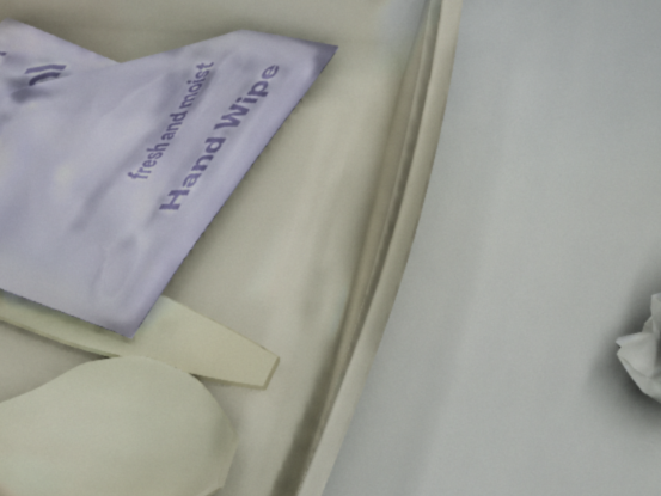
### How much is the distance from the plastic spoon at pixel 117,445 to the hand wipe packet at pixel 81,200 in cm? Roughly is fine. Answer in JSON.
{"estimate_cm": 5}

### Would the hand wipe packet at pixel 81,200 be more than 70 cm from the camera in this shot? Answer in JSON.
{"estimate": false}

### What's the range from the camera to the plastic spoon at pixel 117,445 in cm? Roughly is fine. Answer in JSON.
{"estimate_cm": 29}

### Tell me if the surface at 37,416 is nearer to the camera than 16 cm. Answer in JSON.
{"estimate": false}

